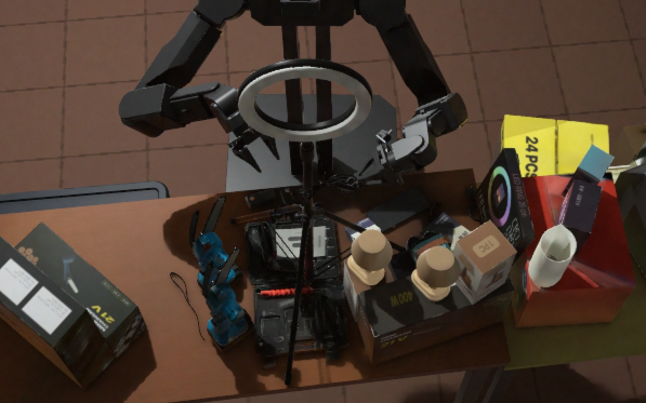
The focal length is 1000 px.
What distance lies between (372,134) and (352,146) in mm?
90

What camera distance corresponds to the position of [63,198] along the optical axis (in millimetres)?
3307

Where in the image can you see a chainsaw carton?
(35,294)

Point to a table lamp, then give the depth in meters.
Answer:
(373, 263), 2.349 meters

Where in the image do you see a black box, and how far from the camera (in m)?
[390,335], 2.404 m

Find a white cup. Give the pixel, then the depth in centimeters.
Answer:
(556, 242), 243.6 centimeters

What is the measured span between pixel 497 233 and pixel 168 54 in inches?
37.24

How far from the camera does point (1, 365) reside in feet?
8.480

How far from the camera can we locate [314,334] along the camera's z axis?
259.7cm

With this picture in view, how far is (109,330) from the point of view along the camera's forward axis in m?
2.486

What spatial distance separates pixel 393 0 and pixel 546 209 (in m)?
0.662

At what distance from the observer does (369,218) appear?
2.731 metres

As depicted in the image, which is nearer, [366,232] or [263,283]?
[366,232]

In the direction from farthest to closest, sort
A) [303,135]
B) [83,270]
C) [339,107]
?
[339,107] → [83,270] → [303,135]

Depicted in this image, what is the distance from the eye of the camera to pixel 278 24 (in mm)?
2554

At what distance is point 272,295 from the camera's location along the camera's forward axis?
2.639 metres

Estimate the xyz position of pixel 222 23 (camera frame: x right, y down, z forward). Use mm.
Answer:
(-252, -447, 2497)

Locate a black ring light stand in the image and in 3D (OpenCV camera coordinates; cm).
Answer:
(277, 126), at (-9.0, -14.7, 196.7)

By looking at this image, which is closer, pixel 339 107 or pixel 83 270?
pixel 83 270

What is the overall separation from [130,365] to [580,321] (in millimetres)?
1199

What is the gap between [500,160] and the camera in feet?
8.476

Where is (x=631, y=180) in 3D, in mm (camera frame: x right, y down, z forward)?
(813, -54, 2626)
